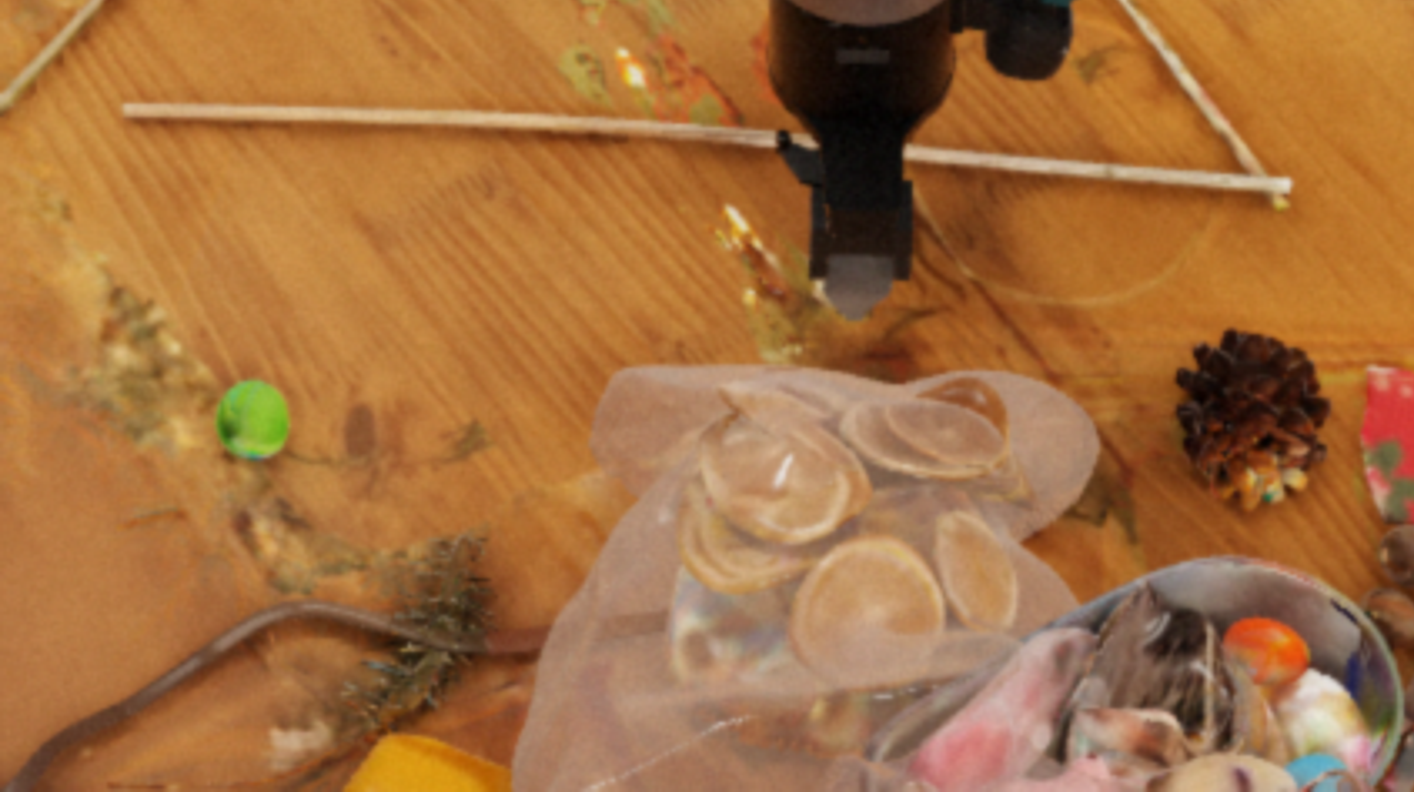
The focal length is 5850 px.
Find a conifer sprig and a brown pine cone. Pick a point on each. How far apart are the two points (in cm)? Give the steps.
Conifer sprig: pixel (416, 680), depth: about 209.4 cm
Brown pine cone: pixel (1261, 436), depth: about 215.4 cm
Gap across the image: about 31.8 cm
Depth gap = 215.4 - 209.4 = 6.0 cm
Total distance = sqrt(gap across the image^2 + depth gap^2) = sqrt(31.8^2 + 6.0^2) = 32.4 cm
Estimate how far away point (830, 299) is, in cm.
212.0
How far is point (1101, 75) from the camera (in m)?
2.282
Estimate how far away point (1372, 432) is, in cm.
219.9
